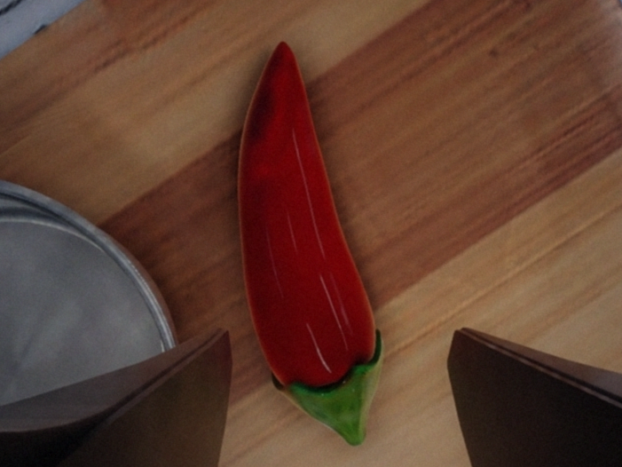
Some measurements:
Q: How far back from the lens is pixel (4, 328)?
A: Approx. 0.154 meters
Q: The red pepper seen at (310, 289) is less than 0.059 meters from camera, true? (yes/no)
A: No
